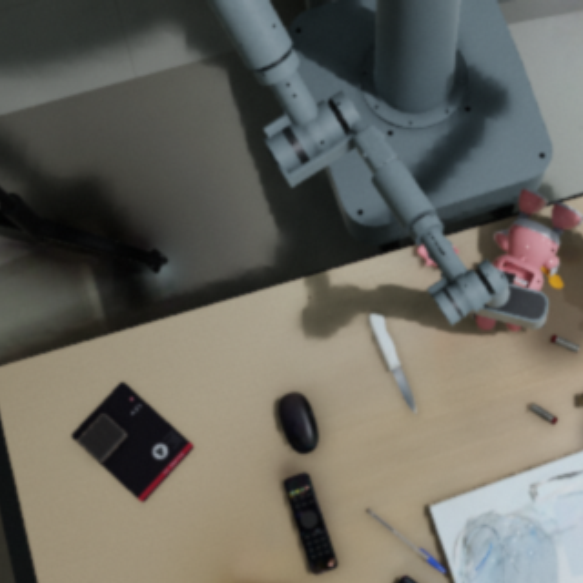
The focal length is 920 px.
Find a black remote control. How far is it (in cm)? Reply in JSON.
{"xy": [308, 509], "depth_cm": 150.8}
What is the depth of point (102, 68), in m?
2.503
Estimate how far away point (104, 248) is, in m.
2.303
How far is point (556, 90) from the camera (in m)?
2.491
